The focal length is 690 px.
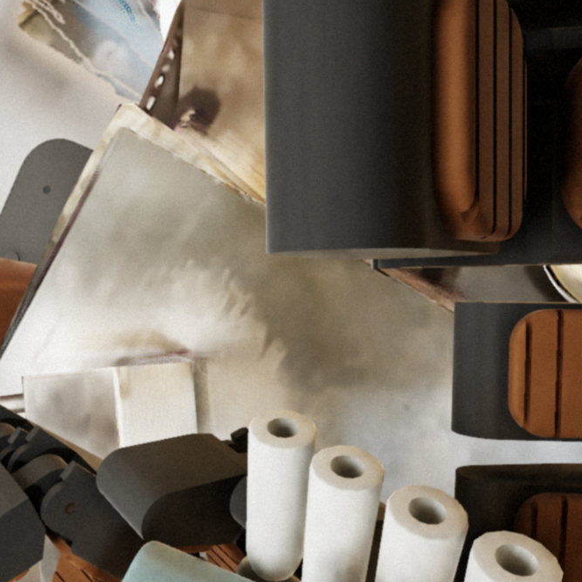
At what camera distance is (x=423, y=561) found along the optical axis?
8.0 cm

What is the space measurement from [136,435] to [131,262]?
12.2 cm

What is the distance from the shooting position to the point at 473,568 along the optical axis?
7.6 cm

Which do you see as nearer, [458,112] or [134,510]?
[458,112]

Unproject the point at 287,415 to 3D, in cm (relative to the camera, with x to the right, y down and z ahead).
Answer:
(-0.1, 1.8, 9.8)

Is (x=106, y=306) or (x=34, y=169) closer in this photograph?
(x=106, y=306)

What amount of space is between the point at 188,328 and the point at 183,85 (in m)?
0.20

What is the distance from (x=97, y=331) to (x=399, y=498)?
32.2cm

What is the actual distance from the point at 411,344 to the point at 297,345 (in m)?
0.06

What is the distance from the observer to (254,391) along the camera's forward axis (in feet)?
1.19

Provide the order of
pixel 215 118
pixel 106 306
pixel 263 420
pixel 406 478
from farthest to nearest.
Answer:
pixel 215 118 → pixel 106 306 → pixel 406 478 → pixel 263 420

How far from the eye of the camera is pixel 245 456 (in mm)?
149

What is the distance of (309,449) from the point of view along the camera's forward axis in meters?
0.09

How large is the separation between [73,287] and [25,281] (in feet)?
1.07

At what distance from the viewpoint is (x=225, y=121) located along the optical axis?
478mm

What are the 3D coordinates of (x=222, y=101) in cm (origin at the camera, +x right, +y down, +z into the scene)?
(-4.8, -13.0, 47.9)

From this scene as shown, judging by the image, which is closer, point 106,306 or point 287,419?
point 287,419

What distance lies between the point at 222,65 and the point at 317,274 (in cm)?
20.0

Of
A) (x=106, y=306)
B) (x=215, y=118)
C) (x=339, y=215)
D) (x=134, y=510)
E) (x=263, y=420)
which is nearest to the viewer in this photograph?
(x=339, y=215)

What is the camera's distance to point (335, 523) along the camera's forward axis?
87 mm

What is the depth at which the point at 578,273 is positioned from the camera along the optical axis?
0.42 meters

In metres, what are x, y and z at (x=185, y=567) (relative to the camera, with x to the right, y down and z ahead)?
(-0.015, 0.039, 0.096)

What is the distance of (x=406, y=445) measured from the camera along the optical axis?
1.130ft
